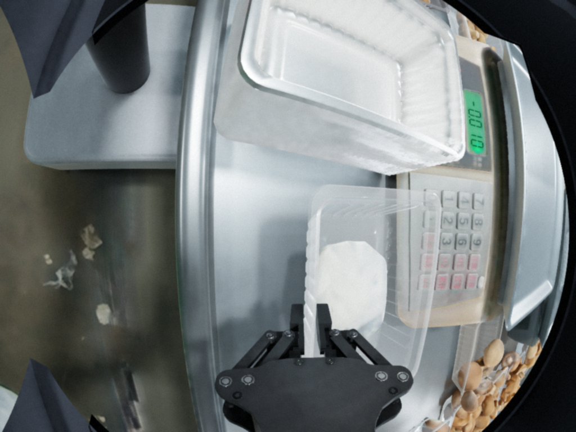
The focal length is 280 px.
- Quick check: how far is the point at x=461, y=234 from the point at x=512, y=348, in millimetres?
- It comes to 617 mm.
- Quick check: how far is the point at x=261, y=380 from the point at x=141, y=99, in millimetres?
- It comes to 709 mm.
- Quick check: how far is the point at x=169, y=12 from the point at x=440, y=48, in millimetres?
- It comes to 754 mm.
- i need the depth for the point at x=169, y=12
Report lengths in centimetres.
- Close to 59.4 cm.
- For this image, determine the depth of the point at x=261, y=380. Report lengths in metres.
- 0.110 m.
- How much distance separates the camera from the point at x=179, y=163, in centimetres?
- That's 18.2 cm.
